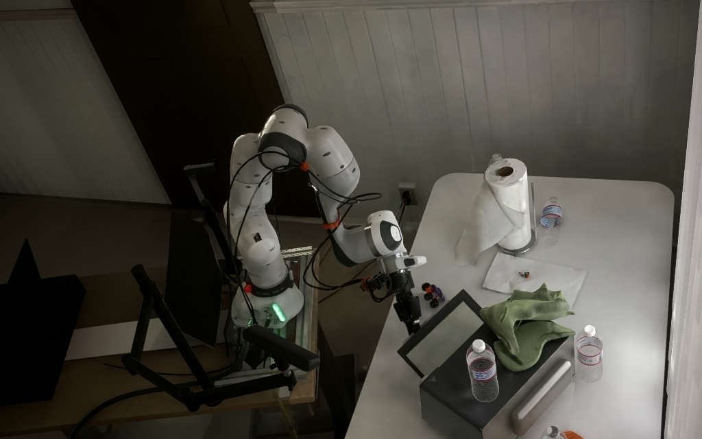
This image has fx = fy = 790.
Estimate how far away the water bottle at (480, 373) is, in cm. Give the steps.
True size ≈ 6.1 cm
Opposite edges: (469, 375), (496, 371)
Size in pixels = √((496 - 469)² + (375 - 371)²) = 27 px
Depth = focal length × true size / size in pixels = 790 × 6.1 / 27 = 178.5 cm
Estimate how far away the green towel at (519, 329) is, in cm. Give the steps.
True size ≈ 21.3 cm
Opposite edges: (493, 345), (567, 302)
Size in pixels = √((567 - 493)² + (345 - 302)²) = 86 px
Depth = focal length × true size / size in pixels = 790 × 21.3 / 86 = 195.7 cm
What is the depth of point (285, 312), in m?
2.371
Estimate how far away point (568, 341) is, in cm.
198.0
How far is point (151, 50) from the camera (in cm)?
344.2
